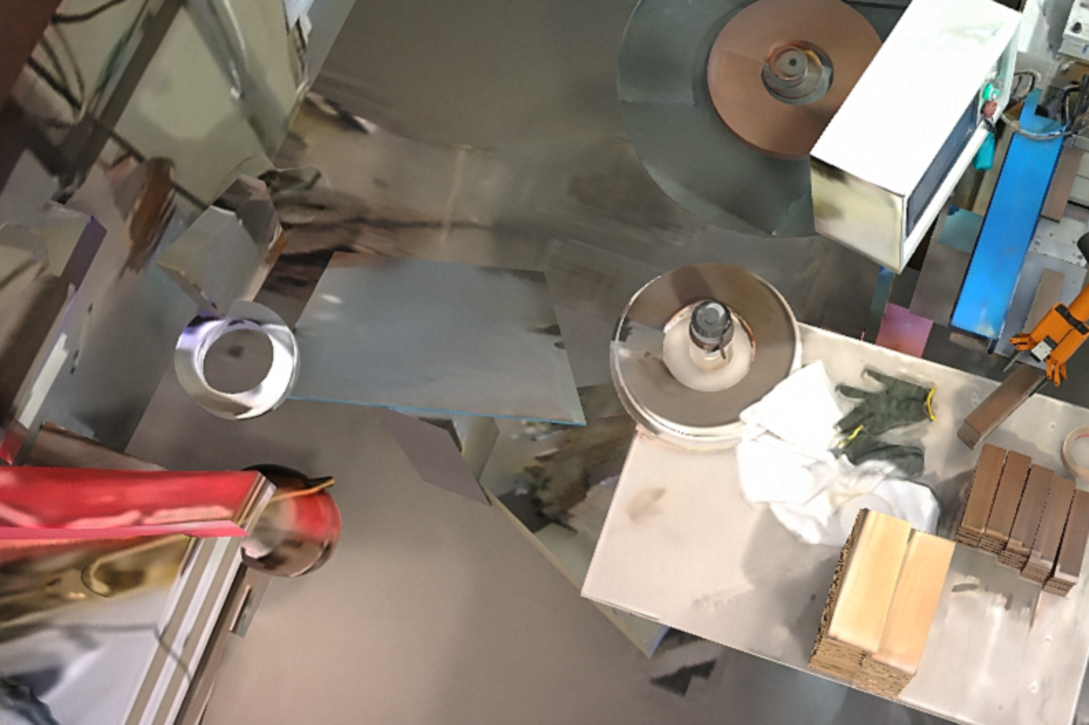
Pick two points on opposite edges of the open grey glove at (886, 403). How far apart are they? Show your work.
Physical size ~ 17.3 cm
Endpoints: (847, 402), (930, 405)
Size in the image = sqrt((930 - 847)**2 + (405 - 402)**2) = 83 px
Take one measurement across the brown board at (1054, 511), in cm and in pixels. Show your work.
Physical size ~ 18.4 cm
Endpoints: (1039, 566), (1064, 479)
Size in the image = sqrt((1064 - 1039)**2 + (566 - 479)**2) = 91 px
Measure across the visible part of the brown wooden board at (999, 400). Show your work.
Physical size ~ 17.9 cm
Endpoints: (971, 428), (1033, 369)
Size in the image = sqrt((1033 - 971)**2 + (428 - 369)**2) = 86 px
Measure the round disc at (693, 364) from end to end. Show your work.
Physical size ~ 39.0 cm
Endpoints: (653, 419), (759, 277)
Size in the image = sqrt((759 - 653)**2 + (419 - 277)**2) = 177 px
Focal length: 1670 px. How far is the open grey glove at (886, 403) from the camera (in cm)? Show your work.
Depth = focal length * physical size / size in the image = 1670 * 17.3 / 83 = 348.1 cm
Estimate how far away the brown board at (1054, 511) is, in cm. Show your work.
Depth = focal length * physical size / size in the image = 1670 * 18.4 / 91 = 337.7 cm
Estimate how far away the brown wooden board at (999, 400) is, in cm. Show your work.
Depth = focal length * physical size / size in the image = 1670 * 17.9 / 86 = 347.6 cm
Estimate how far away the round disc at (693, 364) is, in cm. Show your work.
Depth = focal length * physical size / size in the image = 1670 * 39.0 / 177 = 368.0 cm
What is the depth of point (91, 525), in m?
3.62
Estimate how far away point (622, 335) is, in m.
3.60
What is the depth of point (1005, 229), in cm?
351.9
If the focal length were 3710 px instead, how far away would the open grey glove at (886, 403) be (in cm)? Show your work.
Depth = focal length * physical size / size in the image = 3710 * 17.3 / 83 = 773.3 cm
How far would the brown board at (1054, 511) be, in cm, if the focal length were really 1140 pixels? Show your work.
Depth = focal length * physical size / size in the image = 1140 * 18.4 / 91 = 230.5 cm
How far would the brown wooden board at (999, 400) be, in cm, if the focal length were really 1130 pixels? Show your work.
Depth = focal length * physical size / size in the image = 1130 * 17.9 / 86 = 235.2 cm
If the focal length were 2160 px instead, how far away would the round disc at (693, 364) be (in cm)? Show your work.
Depth = focal length * physical size / size in the image = 2160 * 39.0 / 177 = 475.9 cm
